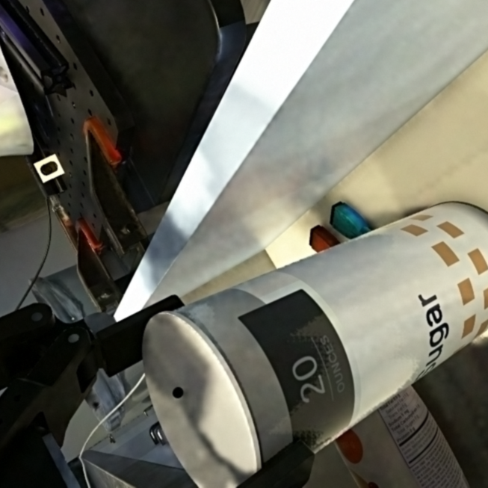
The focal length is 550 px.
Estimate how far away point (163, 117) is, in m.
0.351
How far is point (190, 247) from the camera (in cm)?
27.7
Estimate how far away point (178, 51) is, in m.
0.298
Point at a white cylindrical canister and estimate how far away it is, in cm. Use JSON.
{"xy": [300, 365], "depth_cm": 19.1}
